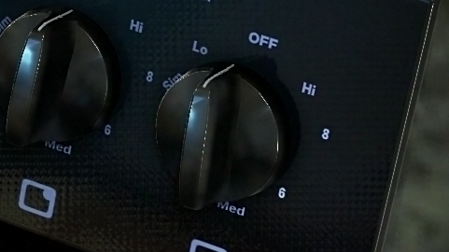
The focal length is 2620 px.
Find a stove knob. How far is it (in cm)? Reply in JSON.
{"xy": [75, 79], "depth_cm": 97.1}
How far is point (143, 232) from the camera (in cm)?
99.0
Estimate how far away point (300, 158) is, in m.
0.95
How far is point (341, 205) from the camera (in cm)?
94.9
